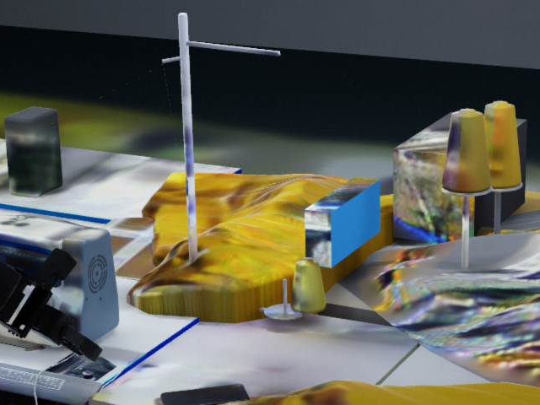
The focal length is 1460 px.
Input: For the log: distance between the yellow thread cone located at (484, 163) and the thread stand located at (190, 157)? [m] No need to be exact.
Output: 0.6 metres
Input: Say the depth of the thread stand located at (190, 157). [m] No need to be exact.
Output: 3.0 metres
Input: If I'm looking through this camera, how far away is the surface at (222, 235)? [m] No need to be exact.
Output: 3.2 metres
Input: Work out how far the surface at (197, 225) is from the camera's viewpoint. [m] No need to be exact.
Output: 3.6 metres
